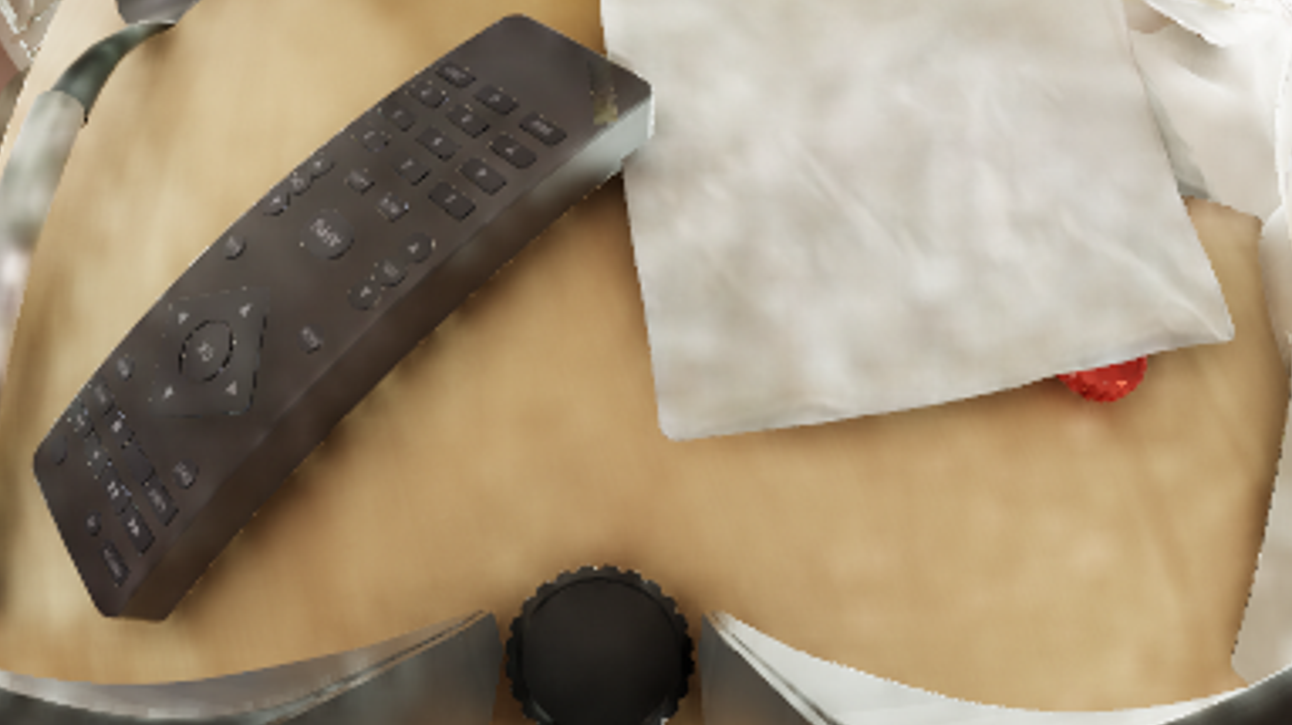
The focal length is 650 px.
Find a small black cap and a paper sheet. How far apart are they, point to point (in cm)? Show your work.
Small black cap: pixel (588, 665), depth ≈ 10.6 cm
Paper sheet: pixel (936, 247), depth ≈ 12.9 cm
Offset across the image ≈ 11.0 cm
Depth offset = 12.9 − 10.6 = 2.3 cm
Straight-line distance = √(offset across the image² + depth offset²) = √(11.0² + 2.3²) = 11.2 cm
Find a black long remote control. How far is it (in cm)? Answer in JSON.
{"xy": [143, 453], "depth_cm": 10.2}
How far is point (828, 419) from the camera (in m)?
0.122
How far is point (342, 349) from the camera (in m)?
0.109
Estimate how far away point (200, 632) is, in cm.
11.1
